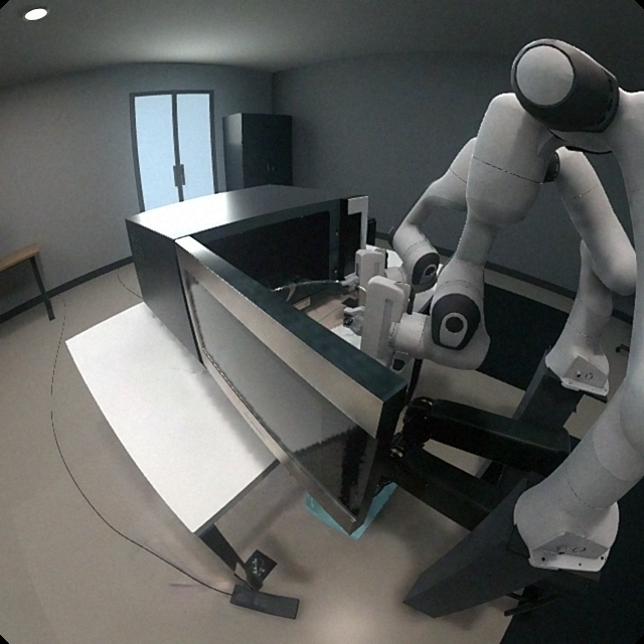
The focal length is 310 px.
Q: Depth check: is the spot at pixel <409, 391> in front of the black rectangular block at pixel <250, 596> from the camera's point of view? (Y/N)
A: N
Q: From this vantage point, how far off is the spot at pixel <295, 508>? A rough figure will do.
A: About 1.10 metres
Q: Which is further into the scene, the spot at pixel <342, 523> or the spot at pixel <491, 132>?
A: The spot at pixel <342, 523>
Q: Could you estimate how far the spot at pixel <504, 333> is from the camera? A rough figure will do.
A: About 2.18 metres
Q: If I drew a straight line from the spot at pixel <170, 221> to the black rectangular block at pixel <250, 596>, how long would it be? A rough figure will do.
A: About 1.19 metres
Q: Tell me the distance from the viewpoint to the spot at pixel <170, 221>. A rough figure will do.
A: About 0.66 metres
